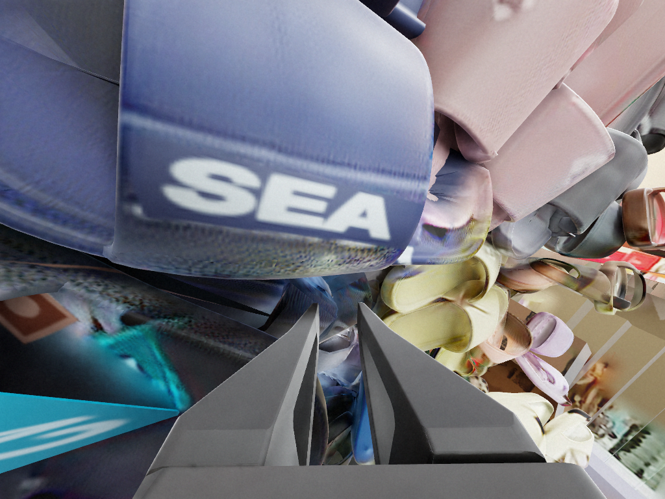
**Between the lilac slippers @ 560,338 and the spot at 238,483, which is at greater depth?**
the lilac slippers @ 560,338

**What is the depth value of the spot at 375,55?**
7.1 centimetres

**Does the spot at 321,433 fall at a range of less than 7.4 centimetres from the camera? Write 1 for yes and 0 for no.**
0

**Measure the straight-line distance from the spot at 17,236 to the lilac slippers @ 560,338.**
78.3 centimetres

**How far is the spot at 61,100 from where the picture was taken?**
6.5 centimetres

**what depth is the spot at 320,457 at**
10.1 centimetres

